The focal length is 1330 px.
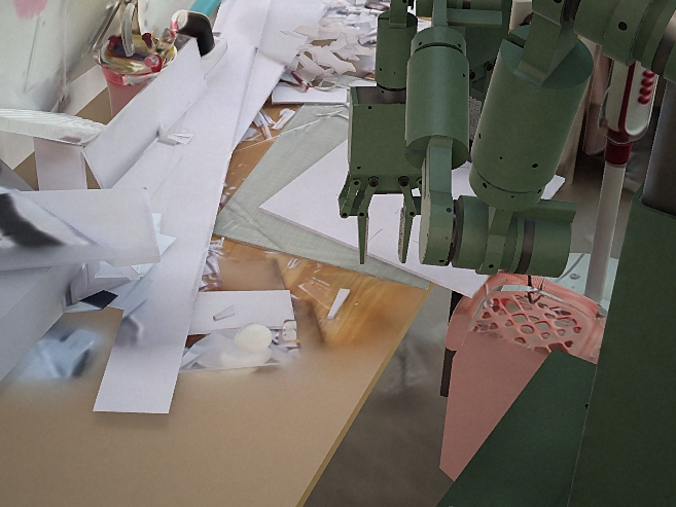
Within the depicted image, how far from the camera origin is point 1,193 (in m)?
1.565

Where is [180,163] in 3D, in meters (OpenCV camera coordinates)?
(-0.211, -0.121, 1.788)

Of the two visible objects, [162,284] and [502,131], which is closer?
[502,131]

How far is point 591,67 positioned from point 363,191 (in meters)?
0.530

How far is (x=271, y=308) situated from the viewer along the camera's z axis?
62.17 inches

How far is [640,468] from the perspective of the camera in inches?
66.40

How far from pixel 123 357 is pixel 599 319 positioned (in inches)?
40.45

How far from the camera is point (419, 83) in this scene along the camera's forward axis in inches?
51.48

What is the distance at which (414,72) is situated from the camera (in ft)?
4.336

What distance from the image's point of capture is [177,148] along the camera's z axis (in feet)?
5.957

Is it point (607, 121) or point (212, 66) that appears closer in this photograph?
point (212, 66)

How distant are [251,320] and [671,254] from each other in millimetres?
485

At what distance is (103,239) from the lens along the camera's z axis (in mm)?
1505

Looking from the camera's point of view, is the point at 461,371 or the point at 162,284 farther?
the point at 461,371

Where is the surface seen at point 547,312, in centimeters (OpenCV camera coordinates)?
(35.9, 10.0, 228.2)

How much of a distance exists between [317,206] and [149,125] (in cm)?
26.3

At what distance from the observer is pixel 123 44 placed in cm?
182.3
